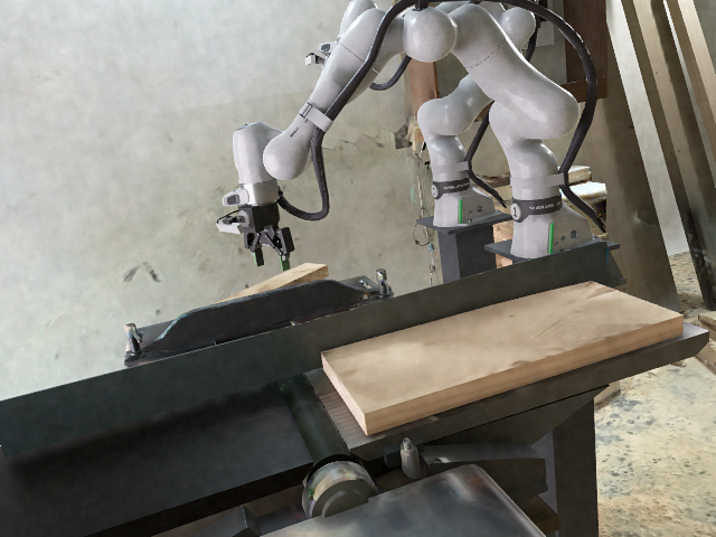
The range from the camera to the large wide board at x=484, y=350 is 0.97 m.
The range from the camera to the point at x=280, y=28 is 2.11 m.
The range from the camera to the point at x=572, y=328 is 1.00 m.
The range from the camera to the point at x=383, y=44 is 1.23 m.
